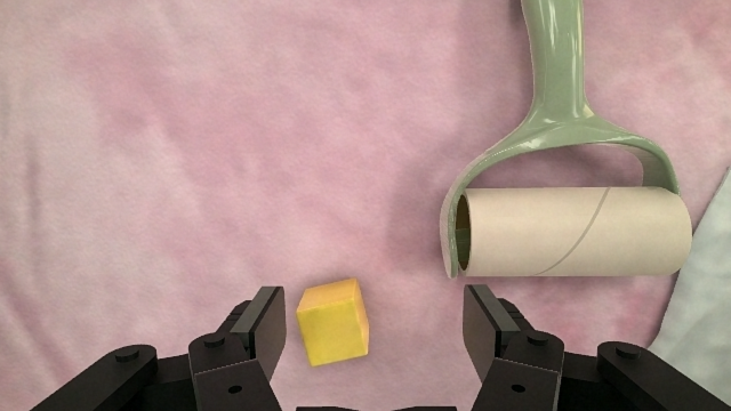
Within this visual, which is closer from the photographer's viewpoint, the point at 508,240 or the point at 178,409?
the point at 178,409

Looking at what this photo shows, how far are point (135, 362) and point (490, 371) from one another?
3.04 inches

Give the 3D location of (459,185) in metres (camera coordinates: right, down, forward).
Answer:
(0.045, -0.009, 0.206)

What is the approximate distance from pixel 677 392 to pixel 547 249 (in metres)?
0.119

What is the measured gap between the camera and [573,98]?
194 millimetres

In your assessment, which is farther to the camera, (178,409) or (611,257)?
(611,257)

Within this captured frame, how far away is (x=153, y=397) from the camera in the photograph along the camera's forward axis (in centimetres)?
9.9

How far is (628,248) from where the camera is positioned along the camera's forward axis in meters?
0.199

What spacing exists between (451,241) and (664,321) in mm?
142

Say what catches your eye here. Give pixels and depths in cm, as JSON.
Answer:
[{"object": "lint roller", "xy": [557, 78], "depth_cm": 19.1}, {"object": "paper roll", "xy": [658, 214], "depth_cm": 19.9}, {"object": "yellow block", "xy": [332, 329], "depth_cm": 22.3}]

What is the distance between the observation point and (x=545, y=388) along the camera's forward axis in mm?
78

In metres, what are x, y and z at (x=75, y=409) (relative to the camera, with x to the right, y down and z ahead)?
(-0.054, 0.038, 0.082)

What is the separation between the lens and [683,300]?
0.243 metres

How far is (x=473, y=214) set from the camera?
7.96 inches

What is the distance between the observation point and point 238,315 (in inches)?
5.26

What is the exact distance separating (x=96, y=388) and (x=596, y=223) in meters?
0.197

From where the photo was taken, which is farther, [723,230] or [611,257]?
[723,230]

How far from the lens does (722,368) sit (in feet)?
0.833
